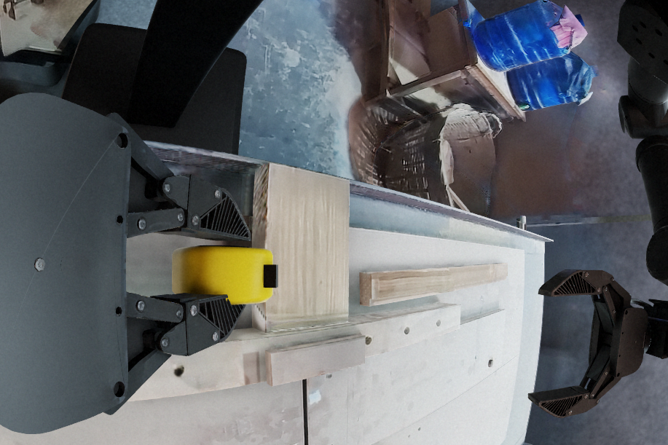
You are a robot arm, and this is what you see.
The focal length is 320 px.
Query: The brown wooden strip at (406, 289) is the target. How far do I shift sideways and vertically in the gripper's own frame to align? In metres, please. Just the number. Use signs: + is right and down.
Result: [0.123, 0.023]
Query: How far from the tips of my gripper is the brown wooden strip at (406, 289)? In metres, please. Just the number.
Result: 0.236
